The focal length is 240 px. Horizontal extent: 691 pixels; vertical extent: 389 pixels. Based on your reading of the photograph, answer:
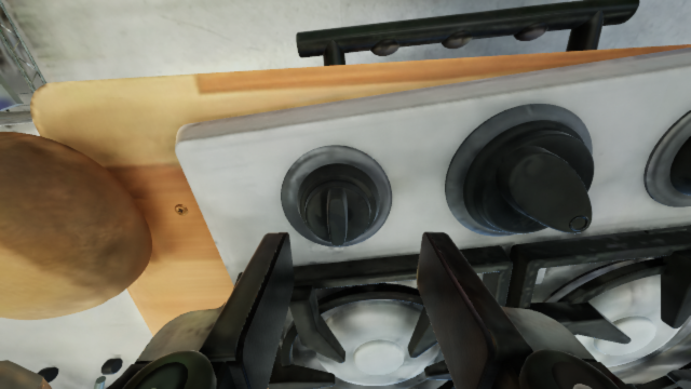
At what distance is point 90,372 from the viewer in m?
1.142

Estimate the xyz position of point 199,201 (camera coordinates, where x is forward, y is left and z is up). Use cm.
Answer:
(11.0, 6.8, -0.3)

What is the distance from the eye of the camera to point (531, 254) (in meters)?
0.109

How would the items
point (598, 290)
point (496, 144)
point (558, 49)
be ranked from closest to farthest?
1. point (496, 144)
2. point (598, 290)
3. point (558, 49)

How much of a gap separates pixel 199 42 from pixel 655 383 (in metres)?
0.867

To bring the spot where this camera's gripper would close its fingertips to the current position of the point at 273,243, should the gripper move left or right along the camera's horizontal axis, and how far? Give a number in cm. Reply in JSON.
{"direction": "left", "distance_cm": 2.4}

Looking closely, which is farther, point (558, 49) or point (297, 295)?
point (558, 49)

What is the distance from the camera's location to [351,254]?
12.1 cm

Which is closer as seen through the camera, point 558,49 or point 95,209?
point 95,209

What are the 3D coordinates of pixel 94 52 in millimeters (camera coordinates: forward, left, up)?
(595, 635, 359)

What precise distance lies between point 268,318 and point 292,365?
0.115 meters

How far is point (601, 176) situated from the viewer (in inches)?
4.07

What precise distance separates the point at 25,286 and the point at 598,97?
0.226 meters

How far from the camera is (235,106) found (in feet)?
0.352

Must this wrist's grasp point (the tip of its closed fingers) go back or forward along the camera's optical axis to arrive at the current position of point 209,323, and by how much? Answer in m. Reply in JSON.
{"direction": "back", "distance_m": 0.032}

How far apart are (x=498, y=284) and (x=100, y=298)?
0.182m

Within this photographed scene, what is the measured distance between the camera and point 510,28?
0.145m

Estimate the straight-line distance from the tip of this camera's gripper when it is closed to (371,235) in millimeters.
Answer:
36

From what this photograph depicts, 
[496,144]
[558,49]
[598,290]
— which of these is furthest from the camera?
[558,49]

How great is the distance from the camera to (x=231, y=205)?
110 millimetres

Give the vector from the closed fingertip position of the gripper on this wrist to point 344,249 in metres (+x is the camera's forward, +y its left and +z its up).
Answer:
(0.041, 0.004, -0.009)

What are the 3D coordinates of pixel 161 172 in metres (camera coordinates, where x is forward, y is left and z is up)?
(0.120, 0.094, 0.011)

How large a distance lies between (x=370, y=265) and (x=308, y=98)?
0.278ft

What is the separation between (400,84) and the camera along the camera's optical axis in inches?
4.08

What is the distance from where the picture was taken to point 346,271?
11.6 centimetres

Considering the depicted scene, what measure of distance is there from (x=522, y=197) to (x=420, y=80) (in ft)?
0.204
